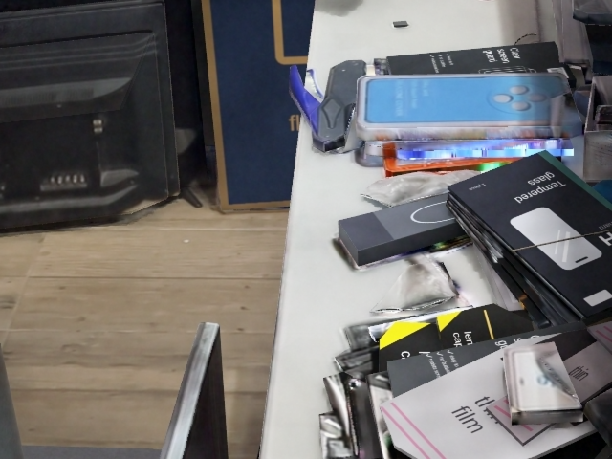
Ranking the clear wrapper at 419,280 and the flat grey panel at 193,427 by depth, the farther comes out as the flat grey panel.
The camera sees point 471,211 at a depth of 108.0 cm.
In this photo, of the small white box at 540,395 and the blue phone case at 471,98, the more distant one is the blue phone case.
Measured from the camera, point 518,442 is 85.2 cm away.
